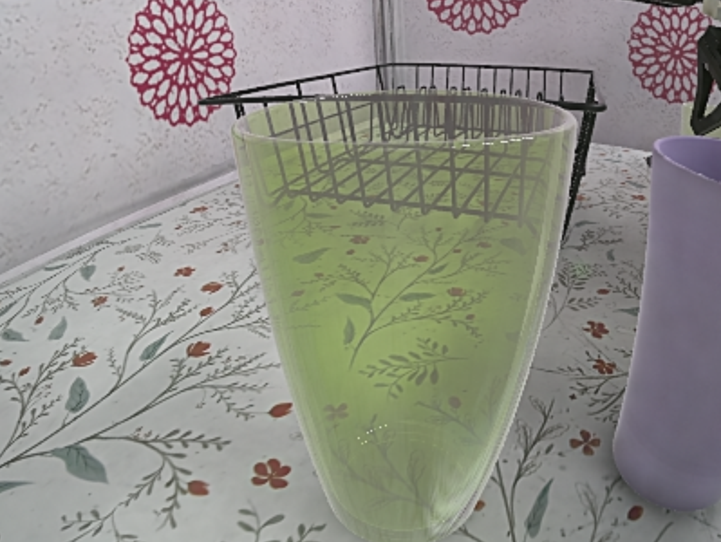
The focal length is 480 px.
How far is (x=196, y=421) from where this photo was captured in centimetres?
21.3

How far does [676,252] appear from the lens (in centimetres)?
11.8

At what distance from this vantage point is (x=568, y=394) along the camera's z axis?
0.22m

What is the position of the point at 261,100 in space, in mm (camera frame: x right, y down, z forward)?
(-77, -134, 354)

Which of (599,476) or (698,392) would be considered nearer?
(698,392)

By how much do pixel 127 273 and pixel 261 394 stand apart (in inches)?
7.73

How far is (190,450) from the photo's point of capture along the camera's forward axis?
19.6cm

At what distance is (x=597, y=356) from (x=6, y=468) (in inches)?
12.19

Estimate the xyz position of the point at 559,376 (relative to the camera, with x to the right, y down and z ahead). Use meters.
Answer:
(0.102, 0.055, 0.228)

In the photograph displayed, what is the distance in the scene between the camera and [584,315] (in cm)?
27.5

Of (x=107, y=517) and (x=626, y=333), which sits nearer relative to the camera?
(x=107, y=517)

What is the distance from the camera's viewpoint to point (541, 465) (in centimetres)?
18.0

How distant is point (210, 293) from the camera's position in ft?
1.06

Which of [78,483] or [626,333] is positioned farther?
[626,333]

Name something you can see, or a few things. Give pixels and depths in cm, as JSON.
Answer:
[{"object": "black dish rack", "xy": [580, 165], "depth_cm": 31.7}, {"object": "tall green clear cup", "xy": [456, 262], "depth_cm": 8.6}]

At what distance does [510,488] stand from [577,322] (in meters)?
0.13

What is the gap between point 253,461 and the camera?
0.628 feet

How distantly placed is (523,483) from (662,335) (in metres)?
0.08
